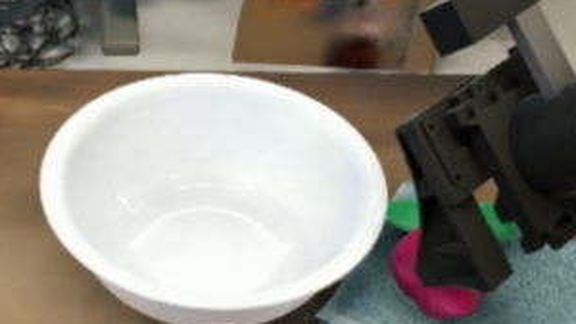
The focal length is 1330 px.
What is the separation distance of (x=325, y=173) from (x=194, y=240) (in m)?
0.095

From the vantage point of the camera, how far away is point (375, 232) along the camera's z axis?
778 mm

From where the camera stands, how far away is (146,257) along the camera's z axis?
836 millimetres

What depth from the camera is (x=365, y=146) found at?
83.6cm

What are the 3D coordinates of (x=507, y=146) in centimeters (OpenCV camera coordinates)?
(11.5, -0.8, 69.3)

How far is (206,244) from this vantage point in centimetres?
85.0

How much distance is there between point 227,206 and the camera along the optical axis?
878 mm

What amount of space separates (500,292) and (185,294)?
0.209 meters

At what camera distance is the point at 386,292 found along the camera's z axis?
32.07 inches

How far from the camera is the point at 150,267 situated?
2.723 ft

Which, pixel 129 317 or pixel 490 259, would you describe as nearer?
pixel 490 259

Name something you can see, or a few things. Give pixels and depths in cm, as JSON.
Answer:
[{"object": "white bowl", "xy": [175, 219], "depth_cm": 86.4}]

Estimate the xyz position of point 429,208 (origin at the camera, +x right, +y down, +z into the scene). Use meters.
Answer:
(0.077, 0.025, 0.727)

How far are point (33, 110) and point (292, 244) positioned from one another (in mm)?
223

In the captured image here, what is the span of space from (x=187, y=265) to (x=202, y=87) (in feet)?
0.394

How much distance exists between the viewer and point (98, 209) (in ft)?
2.756
